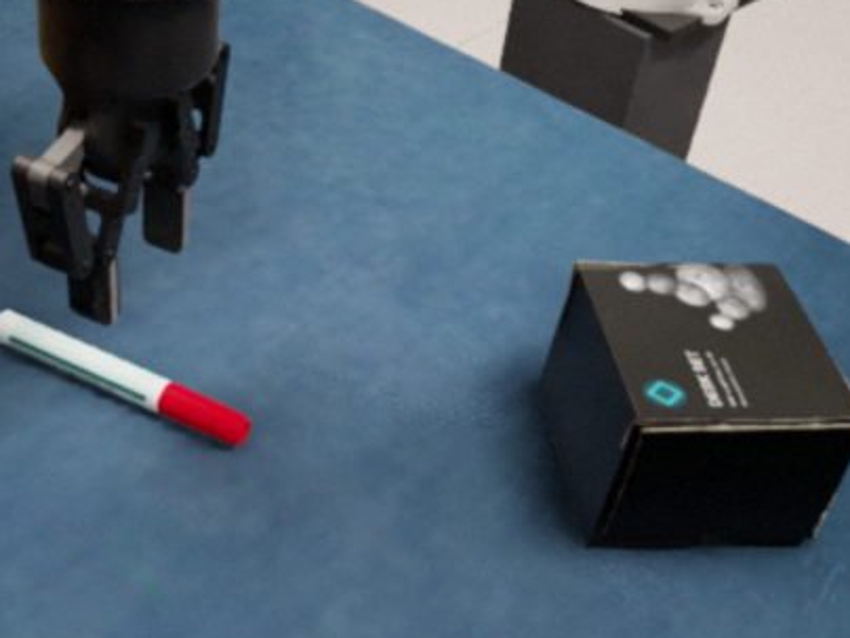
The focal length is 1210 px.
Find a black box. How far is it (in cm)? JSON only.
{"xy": [760, 413], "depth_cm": 52.2}
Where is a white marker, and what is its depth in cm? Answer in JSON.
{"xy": [108, 365], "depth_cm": 61.4}
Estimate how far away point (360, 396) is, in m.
0.633
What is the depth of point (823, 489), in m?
0.538
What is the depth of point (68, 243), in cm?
49.0
